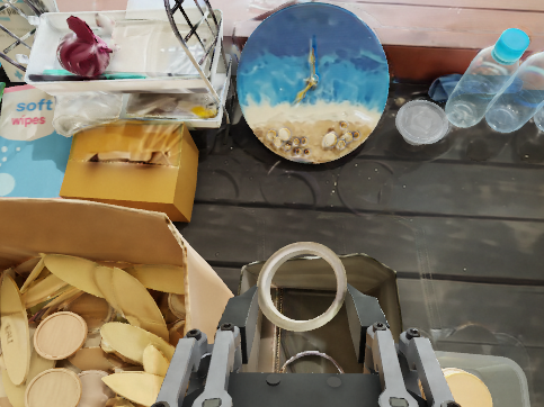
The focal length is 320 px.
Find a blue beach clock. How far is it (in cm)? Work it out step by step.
Position in the image: (312, 92)
Opposite edges: (312, 2), (312, 164)
Span in the image = 164 - 2 = 162 px
Real span ≈ 20.5 cm
Distance from the camera = focal length · real span / span in the image = 320 · 20.5 / 162 = 40.5 cm
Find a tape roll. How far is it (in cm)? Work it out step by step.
Position in the image: (272, 313)
Opposite edges: (301, 241), (301, 331)
Span in the image = 331 - 241 = 90 px
Real span ≈ 5.1 cm
Distance from the camera = focal length · real span / span in the image = 320 · 5.1 / 90 = 18.1 cm
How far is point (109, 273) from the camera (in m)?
0.326
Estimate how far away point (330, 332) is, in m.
0.383
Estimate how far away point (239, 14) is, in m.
0.505
